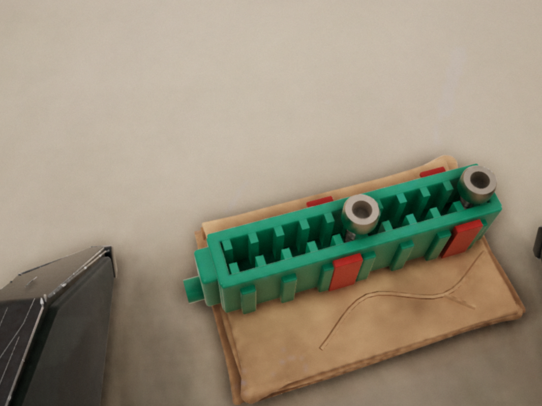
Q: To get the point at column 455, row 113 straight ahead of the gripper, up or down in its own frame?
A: up
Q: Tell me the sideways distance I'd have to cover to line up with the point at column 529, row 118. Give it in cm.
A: right 4.5 cm
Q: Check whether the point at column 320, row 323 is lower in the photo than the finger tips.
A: yes
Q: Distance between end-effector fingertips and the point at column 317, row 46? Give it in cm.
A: 5.2 cm
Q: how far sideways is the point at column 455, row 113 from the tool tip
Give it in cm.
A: right 3.0 cm
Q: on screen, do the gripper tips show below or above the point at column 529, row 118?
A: below
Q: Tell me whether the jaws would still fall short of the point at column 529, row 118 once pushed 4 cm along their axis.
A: no
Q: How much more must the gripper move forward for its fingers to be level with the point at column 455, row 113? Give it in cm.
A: 3.0 cm
